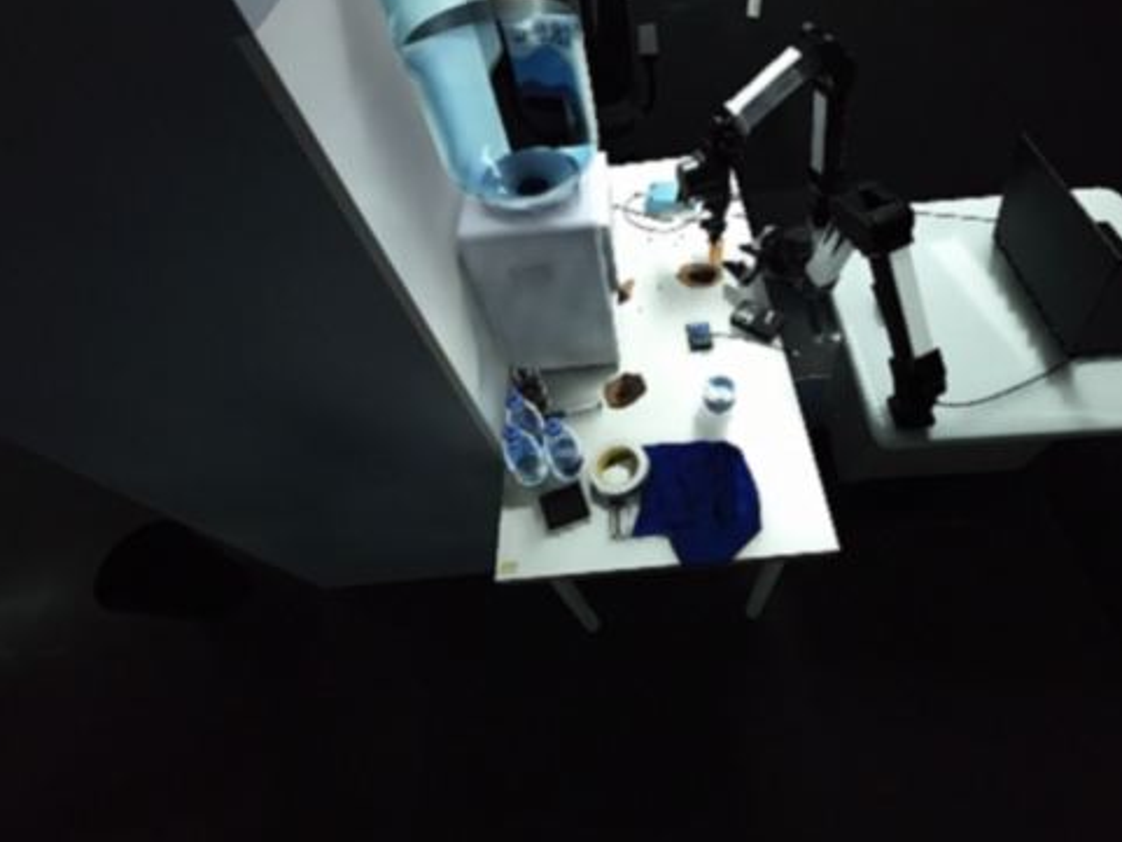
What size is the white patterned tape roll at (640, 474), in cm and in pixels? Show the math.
True span ≈ 11.1 cm
Opposite edges: (590, 468), (647, 468)
Span in the image = 647 - 590 = 57 px
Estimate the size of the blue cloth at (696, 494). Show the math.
True span ≈ 23.9 cm
Opposite edges: (696, 440), (696, 566)
Span in the image = 566 - 440 = 126 px
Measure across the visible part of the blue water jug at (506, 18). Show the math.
True span ≈ 24.9 cm
Opposite edges: (389, 38), (580, 6)
Span in the image = √((580 - 389)² + (38 - 6)²) = 194 px
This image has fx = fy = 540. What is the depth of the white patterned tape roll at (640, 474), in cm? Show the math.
Distance = focal length × true span / span in the image = 540 × 11.1 / 57 = 105.2 cm
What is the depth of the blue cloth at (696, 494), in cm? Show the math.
Distance = focal length × true span / span in the image = 540 × 23.9 / 126 = 102.4 cm
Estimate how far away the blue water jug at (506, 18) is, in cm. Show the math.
Distance = focal length × true span / span in the image = 540 × 24.9 / 194 = 69.3 cm
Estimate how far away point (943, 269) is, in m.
1.247
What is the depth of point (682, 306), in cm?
127.0
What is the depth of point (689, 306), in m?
1.268
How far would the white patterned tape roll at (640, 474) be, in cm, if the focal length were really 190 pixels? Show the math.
Distance = focal length × true span / span in the image = 190 × 11.1 / 57 = 37.0 cm
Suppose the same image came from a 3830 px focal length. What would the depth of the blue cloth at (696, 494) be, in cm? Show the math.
Distance = focal length × true span / span in the image = 3830 × 23.9 / 126 = 726.5 cm
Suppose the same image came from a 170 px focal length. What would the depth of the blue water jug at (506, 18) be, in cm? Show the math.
Distance = focal length × true span / span in the image = 170 × 24.9 / 194 = 21.8 cm
